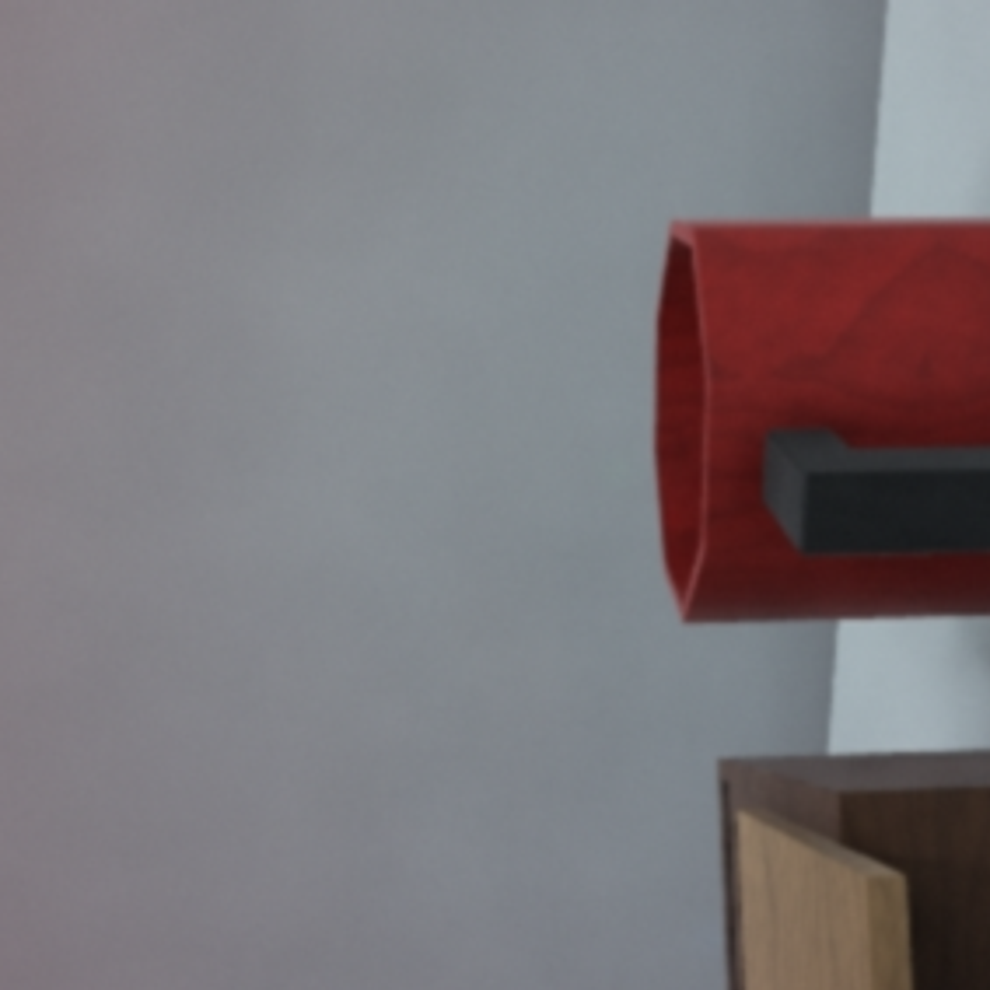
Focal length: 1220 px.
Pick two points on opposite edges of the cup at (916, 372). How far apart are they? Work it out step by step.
True span ≈ 9.2 cm
Opposite edges: (916, 216), (916, 619)
Span in the image = 619 - 216 = 403 px
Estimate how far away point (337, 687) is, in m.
0.527
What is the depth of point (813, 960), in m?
0.202
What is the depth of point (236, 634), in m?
0.515
